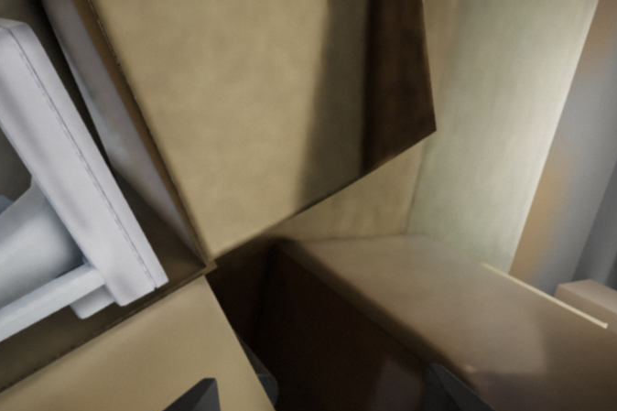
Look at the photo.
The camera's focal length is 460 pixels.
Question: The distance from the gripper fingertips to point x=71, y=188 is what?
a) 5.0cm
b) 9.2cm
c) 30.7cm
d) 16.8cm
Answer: d)

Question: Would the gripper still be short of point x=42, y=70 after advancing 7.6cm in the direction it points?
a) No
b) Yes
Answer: b)

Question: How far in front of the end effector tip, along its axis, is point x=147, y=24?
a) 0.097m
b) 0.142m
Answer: b)

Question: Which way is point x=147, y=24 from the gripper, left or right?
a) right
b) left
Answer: b)

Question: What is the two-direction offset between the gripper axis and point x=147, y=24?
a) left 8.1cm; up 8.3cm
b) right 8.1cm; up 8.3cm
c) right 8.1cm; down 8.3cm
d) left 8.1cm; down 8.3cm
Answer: a)

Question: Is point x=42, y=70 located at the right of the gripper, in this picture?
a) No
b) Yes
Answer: a)

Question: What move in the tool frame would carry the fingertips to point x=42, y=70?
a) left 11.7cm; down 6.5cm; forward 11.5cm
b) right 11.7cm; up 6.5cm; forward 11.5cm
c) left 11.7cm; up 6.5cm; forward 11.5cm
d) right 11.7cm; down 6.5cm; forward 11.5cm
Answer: c)

